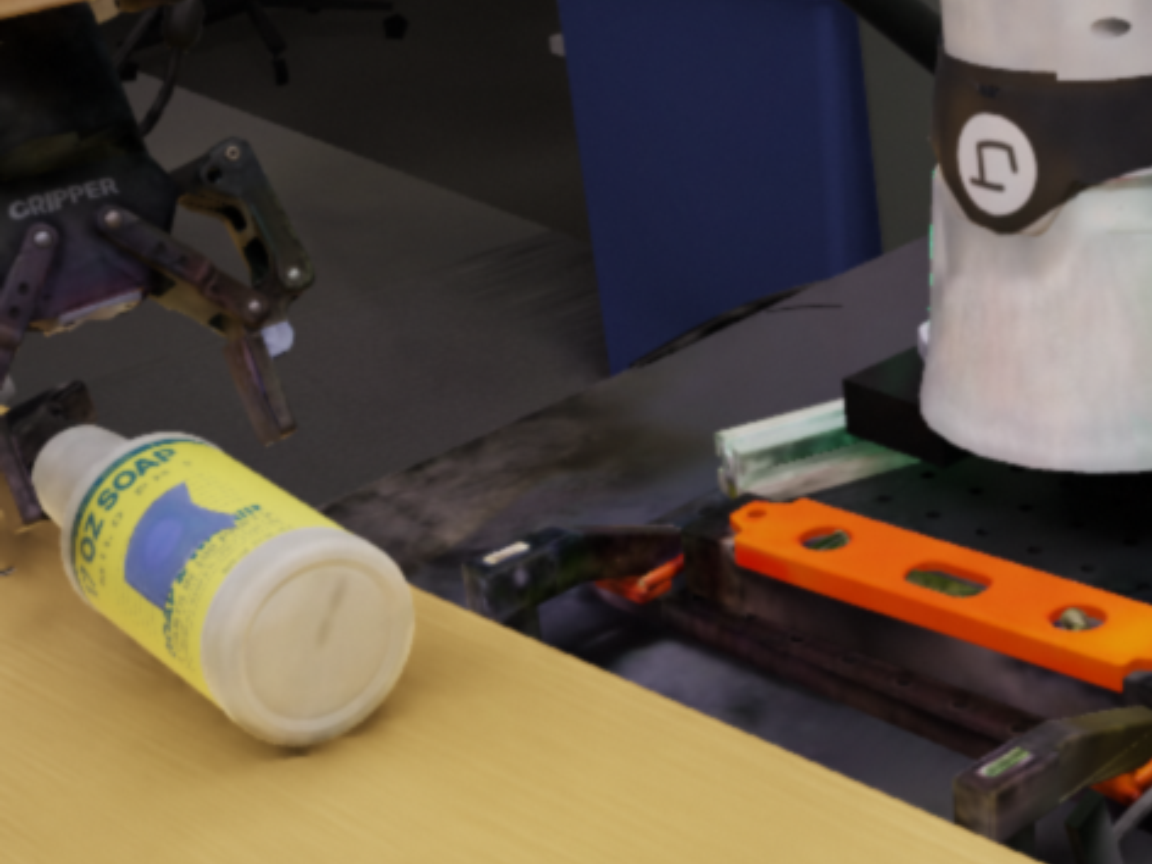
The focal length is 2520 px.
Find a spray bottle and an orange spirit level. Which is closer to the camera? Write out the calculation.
Spray bottle: at (196, 565), depth ≈ 78.7 cm
Orange spirit level: at (818, 579), depth ≈ 88.1 cm
Depths: 78.7 < 88.1
Answer: spray bottle
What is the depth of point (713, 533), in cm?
91.9
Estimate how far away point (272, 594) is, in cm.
77.0
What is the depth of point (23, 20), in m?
0.832
